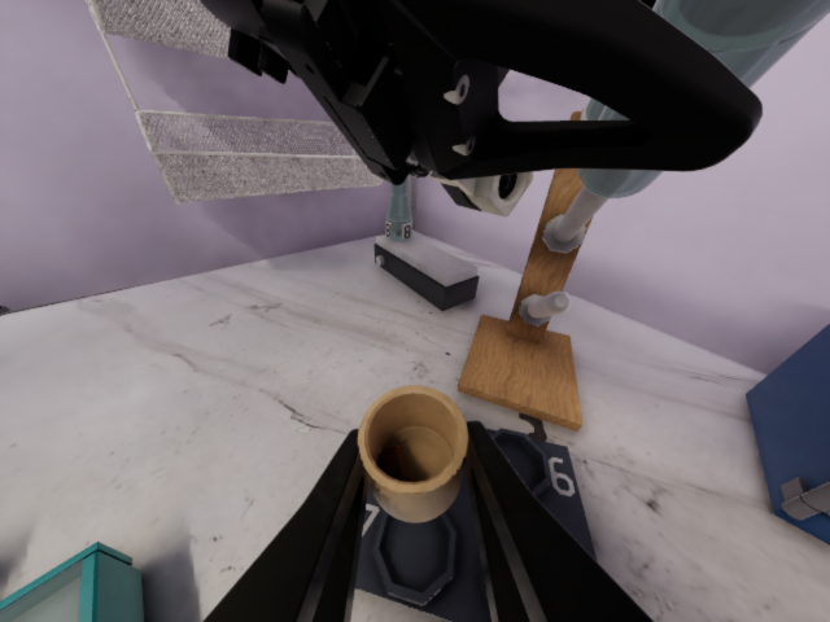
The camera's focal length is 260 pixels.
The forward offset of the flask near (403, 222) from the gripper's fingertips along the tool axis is 15 in.
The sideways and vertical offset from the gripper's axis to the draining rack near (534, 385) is 5 in to the right and 4 in down.
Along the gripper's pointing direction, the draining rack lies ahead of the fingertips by 5 in.
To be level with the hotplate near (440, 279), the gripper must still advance 11 in.
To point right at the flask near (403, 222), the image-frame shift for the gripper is up.
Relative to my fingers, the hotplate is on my right.
